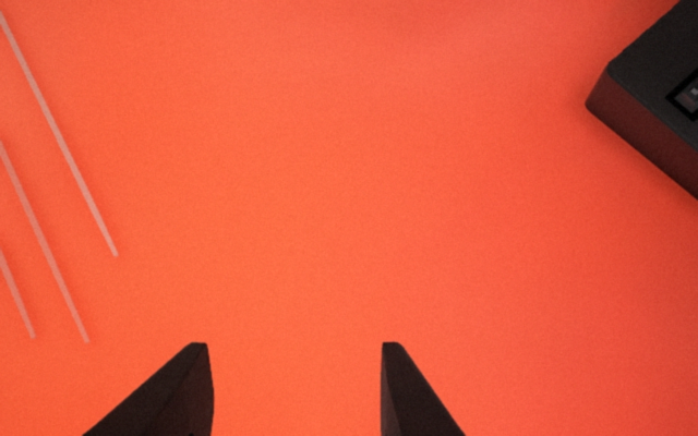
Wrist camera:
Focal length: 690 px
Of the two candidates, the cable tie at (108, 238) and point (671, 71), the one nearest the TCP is the cable tie at (108, 238).
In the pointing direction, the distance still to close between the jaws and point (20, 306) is 9.6 cm.
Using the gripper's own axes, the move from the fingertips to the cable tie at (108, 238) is 7.5 cm to the left, 4.6 cm down and 11.5 cm forward.
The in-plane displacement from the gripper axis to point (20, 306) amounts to 10.2 cm to the left and 6.2 cm down.
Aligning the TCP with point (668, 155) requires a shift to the right.
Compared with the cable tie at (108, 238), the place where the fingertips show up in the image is lower.
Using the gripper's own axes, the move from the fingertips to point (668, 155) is 11.9 cm to the right, 2.0 cm down and 12.7 cm forward.
